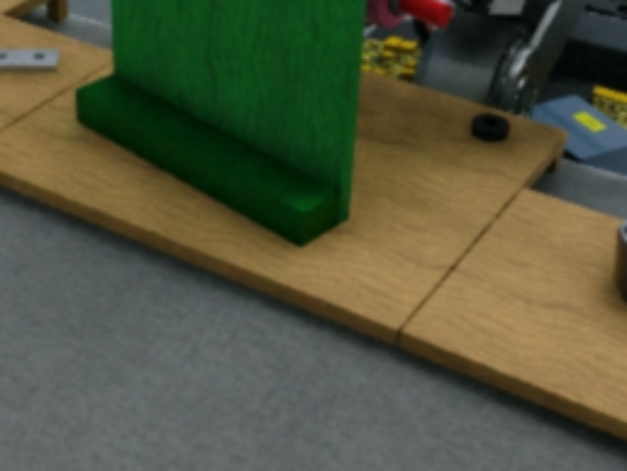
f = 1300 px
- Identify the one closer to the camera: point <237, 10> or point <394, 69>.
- Point <237, 10>.
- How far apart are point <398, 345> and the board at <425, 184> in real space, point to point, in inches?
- 5.4 inches.
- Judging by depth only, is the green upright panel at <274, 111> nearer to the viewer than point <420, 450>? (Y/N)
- N.
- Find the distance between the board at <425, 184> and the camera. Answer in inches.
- 31.1 inches.
